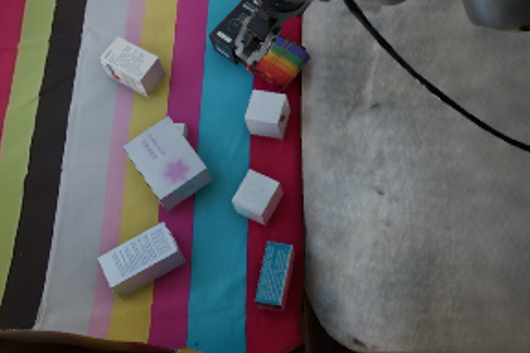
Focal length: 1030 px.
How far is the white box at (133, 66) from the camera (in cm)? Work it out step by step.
True size ≈ 7.8 cm
Edge pixels: (106, 51), (159, 81)
Apparent size = √((159 - 106)² + (81 - 51)²) = 61 px
Depth = focal length × true size / apparent size = 1030 × 7.8 / 61 = 131.7 cm
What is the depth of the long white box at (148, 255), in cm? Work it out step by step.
True size ≈ 8.5 cm
Edge pixels: (107, 278), (174, 242)
Apparent size = √((174 - 107)² + (278 - 242)²) = 76 px
Depth = focal length × true size / apparent size = 1030 × 8.5 / 76 = 115.2 cm
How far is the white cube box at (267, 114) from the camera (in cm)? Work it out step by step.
True size ≈ 5.5 cm
Edge pixels: (264, 136), (271, 92)
Apparent size = √((271 - 264)² + (136 - 92)²) = 45 px
Depth = focal length × true size / apparent size = 1030 × 5.5 / 45 = 125.9 cm
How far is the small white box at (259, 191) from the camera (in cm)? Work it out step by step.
True size ≈ 5.1 cm
Edge pixels: (247, 216), (267, 176)
Apparent size = √((267 - 247)² + (216 - 176)²) = 45 px
Depth = focal length × true size / apparent size = 1030 × 5.1 / 45 = 116.7 cm
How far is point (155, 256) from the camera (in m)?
1.156
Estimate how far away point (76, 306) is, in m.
1.172
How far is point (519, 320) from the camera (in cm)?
108.2
